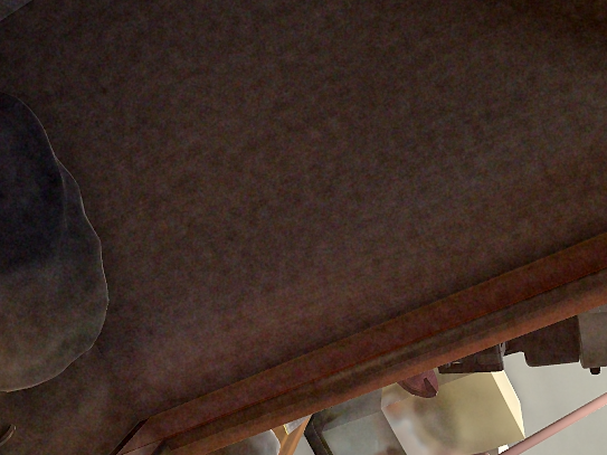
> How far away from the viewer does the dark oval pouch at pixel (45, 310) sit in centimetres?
40.9
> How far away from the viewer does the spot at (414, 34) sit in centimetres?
41.6
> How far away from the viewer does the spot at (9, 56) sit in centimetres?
47.9
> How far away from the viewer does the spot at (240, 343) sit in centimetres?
48.9
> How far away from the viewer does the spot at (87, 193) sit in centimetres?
48.9
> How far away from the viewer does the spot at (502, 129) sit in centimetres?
41.7
